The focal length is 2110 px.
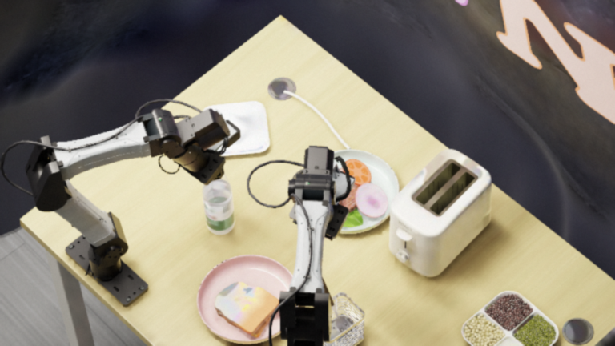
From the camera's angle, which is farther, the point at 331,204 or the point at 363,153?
the point at 363,153

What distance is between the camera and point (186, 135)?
4133 mm

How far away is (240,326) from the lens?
14.188ft

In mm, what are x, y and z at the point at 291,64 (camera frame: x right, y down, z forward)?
(-37, -244, 4744)

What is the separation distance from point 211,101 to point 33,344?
891mm

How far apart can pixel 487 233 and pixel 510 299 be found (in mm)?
177

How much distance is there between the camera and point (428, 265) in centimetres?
436.1

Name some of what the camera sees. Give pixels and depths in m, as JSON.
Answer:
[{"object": "silver wire cutlery holder", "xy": [359, 331], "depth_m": 4.281}, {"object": "white toaster", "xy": [430, 203], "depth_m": 4.322}, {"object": "onion slice", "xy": [375, 202], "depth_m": 4.504}, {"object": "clear water bottle", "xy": [214, 216], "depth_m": 4.425}, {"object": "bread slice", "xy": [253, 307], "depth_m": 4.348}]

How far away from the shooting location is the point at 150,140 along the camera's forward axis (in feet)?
13.377

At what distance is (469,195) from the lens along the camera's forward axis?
4.325 m

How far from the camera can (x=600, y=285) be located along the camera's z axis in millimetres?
4380

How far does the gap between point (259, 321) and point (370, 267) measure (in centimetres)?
27.3

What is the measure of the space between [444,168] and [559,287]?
0.344 meters

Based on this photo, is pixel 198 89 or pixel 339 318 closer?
pixel 339 318

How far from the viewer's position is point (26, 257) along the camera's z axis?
5.335 meters

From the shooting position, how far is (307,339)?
3911 mm

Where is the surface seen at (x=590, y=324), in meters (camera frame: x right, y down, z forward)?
(0.579, 0.311, 4.324)

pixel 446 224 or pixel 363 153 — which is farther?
pixel 363 153
